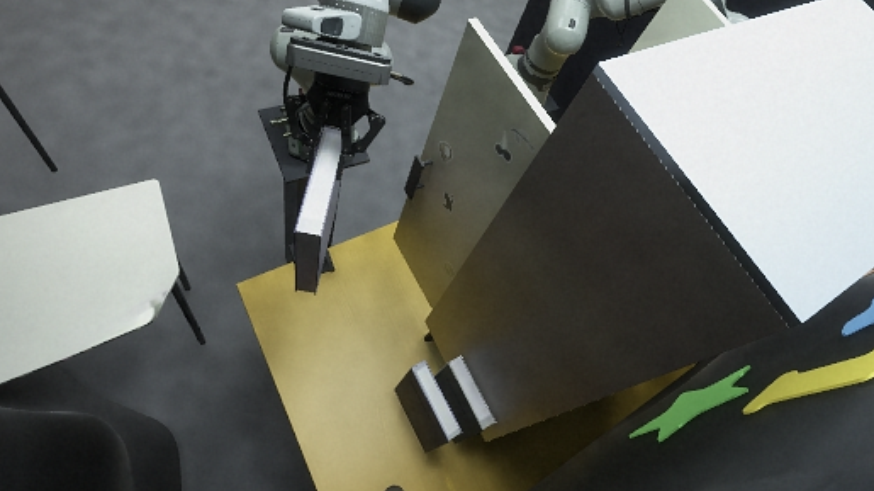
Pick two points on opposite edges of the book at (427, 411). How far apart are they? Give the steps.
Actual size ≈ 16.5 cm
Edges: (407, 372), (444, 443)
Apparent size = √((444 − 407)² + (443 − 372)²) = 80 px
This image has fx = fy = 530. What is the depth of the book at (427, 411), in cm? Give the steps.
Depth = focal length × actual size / apparent size = 530 × 16.5 / 80 = 109.3 cm
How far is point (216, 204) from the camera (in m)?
2.247
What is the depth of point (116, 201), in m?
1.414
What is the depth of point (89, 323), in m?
1.250
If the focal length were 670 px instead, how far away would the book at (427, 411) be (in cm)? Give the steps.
Depth = focal length × actual size / apparent size = 670 × 16.5 / 80 = 138.2 cm
